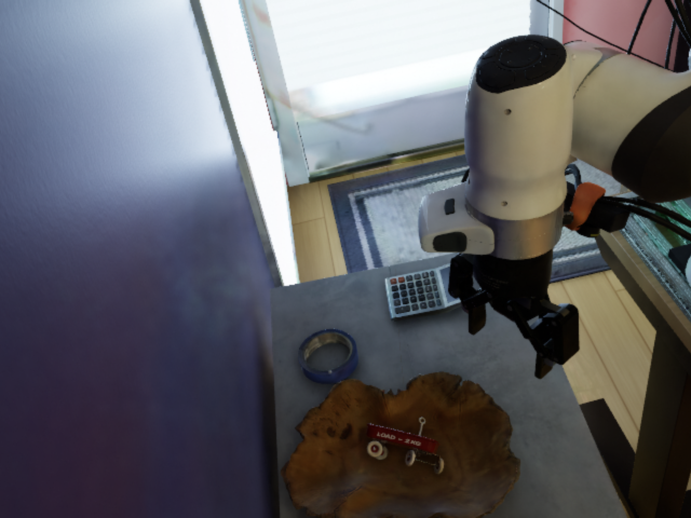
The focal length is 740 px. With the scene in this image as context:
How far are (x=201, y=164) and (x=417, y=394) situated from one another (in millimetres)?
456

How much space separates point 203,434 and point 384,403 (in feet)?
1.264

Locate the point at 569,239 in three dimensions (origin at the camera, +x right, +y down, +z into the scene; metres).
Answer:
(0.733, -0.065, 2.395)

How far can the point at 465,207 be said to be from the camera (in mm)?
656

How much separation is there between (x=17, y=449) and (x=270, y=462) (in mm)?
807

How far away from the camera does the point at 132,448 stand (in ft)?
1.697

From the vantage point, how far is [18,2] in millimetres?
478

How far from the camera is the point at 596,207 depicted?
69.0 centimetres

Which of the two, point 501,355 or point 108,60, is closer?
point 108,60

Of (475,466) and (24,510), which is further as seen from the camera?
(475,466)

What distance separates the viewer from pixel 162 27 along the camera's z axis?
38.54 inches

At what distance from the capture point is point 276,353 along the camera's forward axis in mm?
1225

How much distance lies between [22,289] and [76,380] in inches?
2.93

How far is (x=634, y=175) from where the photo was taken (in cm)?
57.4

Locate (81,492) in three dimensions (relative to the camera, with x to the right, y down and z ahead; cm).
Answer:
(-14.9, 13.2, 41.7)

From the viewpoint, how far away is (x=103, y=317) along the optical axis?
513mm

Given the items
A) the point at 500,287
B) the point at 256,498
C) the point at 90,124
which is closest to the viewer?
the point at 90,124
